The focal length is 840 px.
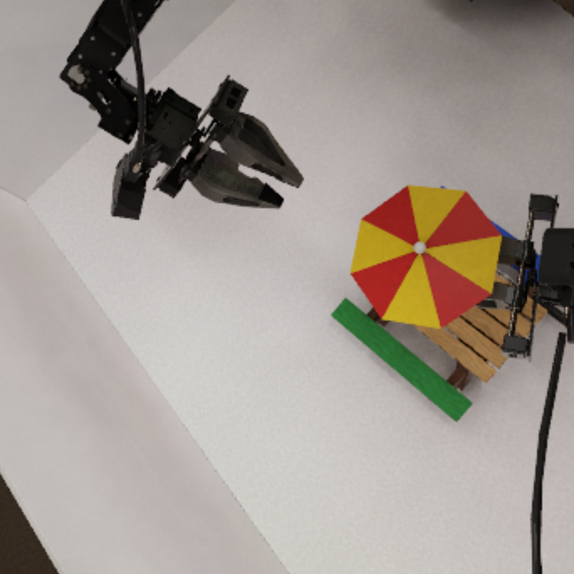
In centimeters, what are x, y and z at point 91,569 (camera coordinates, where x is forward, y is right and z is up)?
(63.4, -14.9, -21.6)

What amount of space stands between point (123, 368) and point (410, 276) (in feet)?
1.450

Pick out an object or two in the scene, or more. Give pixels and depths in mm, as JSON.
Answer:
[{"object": "parasol", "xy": [408, 257], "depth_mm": 768}, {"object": "bench", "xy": [361, 321], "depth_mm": 995}]

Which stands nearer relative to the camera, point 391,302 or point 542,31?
point 391,302

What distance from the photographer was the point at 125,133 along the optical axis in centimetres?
76.5

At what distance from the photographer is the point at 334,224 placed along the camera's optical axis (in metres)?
1.094

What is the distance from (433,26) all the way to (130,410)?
0.629 m

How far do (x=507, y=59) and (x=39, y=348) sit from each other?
672 mm

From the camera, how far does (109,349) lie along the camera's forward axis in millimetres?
1063

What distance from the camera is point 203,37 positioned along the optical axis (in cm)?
121.7

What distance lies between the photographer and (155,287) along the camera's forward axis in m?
1.150

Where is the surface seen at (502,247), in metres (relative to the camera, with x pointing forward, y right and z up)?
(0.777, 0.195, 0.036)

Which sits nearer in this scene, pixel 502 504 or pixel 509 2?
pixel 502 504

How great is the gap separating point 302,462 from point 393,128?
44.1cm

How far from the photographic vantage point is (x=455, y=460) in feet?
3.236

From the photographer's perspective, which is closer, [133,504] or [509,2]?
[133,504]

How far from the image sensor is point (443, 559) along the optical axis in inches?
38.02

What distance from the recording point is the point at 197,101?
3.926 feet
